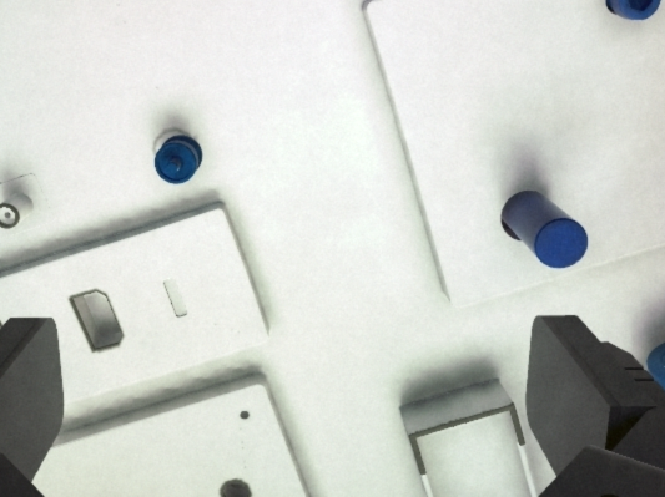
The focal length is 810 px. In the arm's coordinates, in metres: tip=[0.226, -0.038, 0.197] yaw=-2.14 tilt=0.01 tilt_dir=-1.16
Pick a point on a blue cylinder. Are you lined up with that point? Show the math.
Blue cylinder: pixel (532, 212)
Going straight down, the gripper lands at: (295, 197)
Offset right in the image ≈ 0.072 m
Offset up in the image ≈ 0.003 m
Image right, in the arm's axes = (cos(yaw), sin(yaw)) = (cos(-2.14), sin(-2.14)) = (-0.539, -0.842)
Image up, in the arm's axes = (-sin(yaw), cos(yaw)) = (0.842, -0.539)
Move = offset right * image right + offset up * image up = 0.072 * (-0.539, -0.842) + 0.003 * (0.842, -0.539) = (-0.036, -0.062) m
Goal = tip + move = (0.226, -0.038) + (-0.036, -0.062) = (0.190, -0.100) m
Distance to move = sqrt((-0.036)^2 + (-0.062)^2) = 0.072 m
Lined up (within 0.02 m)? 0.072 >= 0.02, so no
